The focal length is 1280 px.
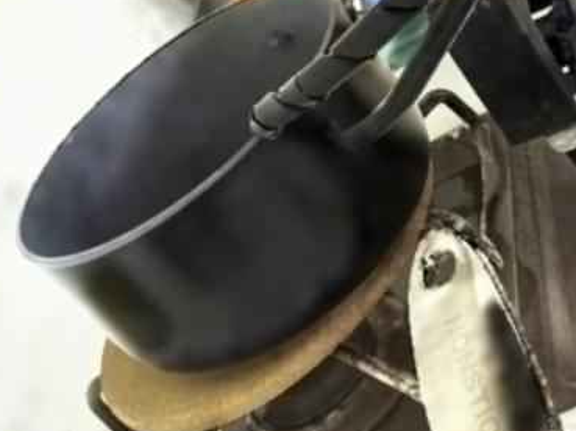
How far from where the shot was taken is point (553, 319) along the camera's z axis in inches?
19.40

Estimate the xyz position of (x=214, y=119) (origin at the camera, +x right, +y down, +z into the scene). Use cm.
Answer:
(-3.5, -4.6, 62.0)

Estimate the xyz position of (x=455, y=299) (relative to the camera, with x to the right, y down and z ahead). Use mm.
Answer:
(43, 21, 326)

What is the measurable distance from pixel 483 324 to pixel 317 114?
17.5cm

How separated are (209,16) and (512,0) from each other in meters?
0.223

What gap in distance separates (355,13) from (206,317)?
14.2 cm

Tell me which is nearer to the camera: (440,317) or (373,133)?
(440,317)

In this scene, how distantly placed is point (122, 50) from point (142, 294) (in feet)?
3.235

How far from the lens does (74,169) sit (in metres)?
0.589

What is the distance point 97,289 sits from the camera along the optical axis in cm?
49.1

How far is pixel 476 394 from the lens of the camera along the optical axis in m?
0.300

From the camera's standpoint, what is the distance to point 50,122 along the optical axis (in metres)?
1.253

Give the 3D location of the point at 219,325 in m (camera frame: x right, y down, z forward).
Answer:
(-0.026, 0.041, 0.486)

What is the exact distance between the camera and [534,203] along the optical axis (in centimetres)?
55.3

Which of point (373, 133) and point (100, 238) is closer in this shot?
point (373, 133)

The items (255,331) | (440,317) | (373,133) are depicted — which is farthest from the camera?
(255,331)

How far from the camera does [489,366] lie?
303 millimetres

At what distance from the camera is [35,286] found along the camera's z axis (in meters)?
0.746

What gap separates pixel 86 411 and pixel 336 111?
0.881ft

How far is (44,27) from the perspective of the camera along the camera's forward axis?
1.324m

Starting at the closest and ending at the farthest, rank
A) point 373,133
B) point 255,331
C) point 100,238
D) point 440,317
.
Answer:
point 440,317
point 373,133
point 255,331
point 100,238

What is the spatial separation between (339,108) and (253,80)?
5.40 inches
